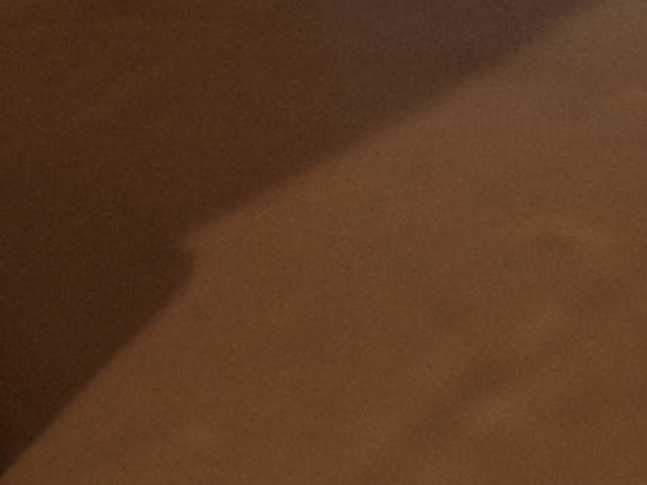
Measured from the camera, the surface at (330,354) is 19.3 in away.
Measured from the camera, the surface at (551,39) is 23.3 in away.
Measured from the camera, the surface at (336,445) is 18.2 in away.
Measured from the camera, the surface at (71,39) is 24.7 in away.
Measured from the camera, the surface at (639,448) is 17.7 in away.
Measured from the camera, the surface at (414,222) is 20.8 in away.
